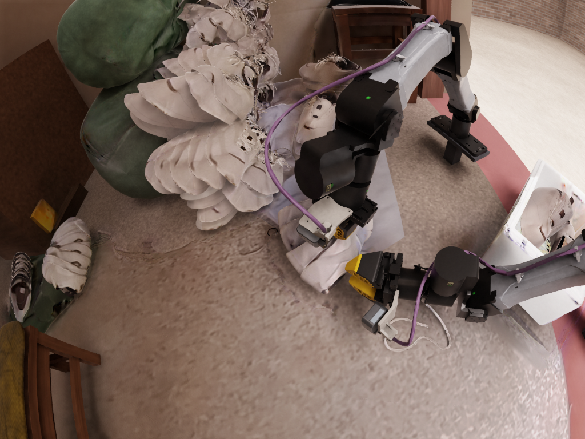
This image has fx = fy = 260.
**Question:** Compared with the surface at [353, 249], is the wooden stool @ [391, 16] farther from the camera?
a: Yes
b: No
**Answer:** a

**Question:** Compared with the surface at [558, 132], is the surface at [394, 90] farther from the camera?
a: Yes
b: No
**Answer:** b

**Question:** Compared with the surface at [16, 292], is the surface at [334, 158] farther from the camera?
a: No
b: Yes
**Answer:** a

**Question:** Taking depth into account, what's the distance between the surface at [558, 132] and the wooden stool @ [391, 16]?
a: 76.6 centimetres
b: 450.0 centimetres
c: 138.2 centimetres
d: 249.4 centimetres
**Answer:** c

